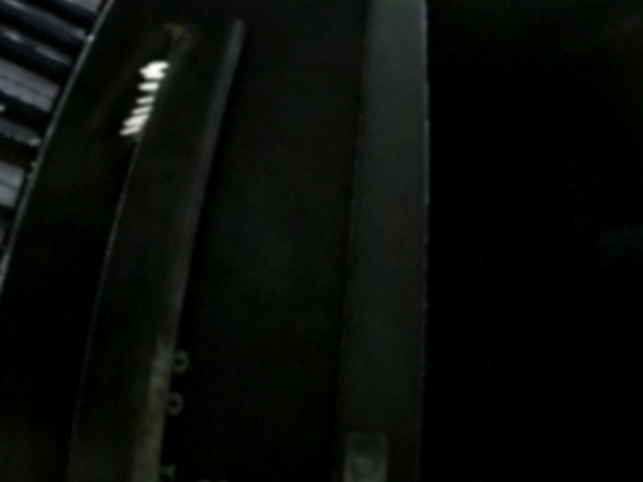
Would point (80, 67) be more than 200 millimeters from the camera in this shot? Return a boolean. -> True
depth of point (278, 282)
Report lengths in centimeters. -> Approximately 20.0 centimeters.
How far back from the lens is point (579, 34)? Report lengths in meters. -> Approximately 0.197 meters.
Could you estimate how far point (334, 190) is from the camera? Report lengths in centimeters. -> Approximately 21.6 centimeters.
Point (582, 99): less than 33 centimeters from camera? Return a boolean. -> True
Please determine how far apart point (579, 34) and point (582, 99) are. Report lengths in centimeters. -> Approximately 3.6 centimeters.
